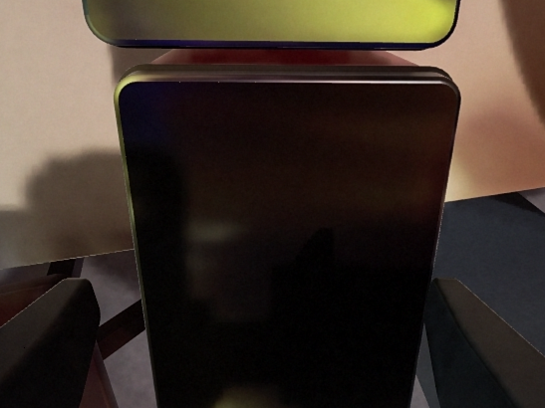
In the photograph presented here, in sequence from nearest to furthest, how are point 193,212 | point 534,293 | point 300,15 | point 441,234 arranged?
point 300,15 < point 193,212 < point 534,293 < point 441,234

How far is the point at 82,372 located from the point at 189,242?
63mm

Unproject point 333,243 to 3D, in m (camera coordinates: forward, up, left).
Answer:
(0.142, -0.012, -0.018)

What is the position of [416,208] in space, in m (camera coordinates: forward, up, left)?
(0.137, -0.001, -0.042)

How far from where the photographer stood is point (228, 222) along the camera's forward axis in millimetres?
139

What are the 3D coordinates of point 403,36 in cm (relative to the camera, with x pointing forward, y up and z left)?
(12.0, 4.2, -3.3)

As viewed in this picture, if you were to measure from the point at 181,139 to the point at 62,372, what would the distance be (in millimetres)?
70

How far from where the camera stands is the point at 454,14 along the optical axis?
118mm

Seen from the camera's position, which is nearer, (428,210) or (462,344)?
(462,344)

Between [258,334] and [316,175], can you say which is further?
[258,334]

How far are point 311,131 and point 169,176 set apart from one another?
0.04 meters

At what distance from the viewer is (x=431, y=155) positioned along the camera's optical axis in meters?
0.13

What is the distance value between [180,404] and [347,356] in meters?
0.06

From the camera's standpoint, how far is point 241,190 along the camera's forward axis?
13.5 cm

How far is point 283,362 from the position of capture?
0.16 m

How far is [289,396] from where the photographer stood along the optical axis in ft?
0.54

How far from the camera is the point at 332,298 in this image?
0.15 m

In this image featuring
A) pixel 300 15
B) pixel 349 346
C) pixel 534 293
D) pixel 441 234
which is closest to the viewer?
pixel 300 15

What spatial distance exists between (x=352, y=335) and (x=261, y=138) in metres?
0.07

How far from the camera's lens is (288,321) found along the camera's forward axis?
0.15 m

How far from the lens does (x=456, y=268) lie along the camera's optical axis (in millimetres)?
389

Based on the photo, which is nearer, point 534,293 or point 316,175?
point 316,175

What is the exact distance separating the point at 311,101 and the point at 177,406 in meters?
0.12
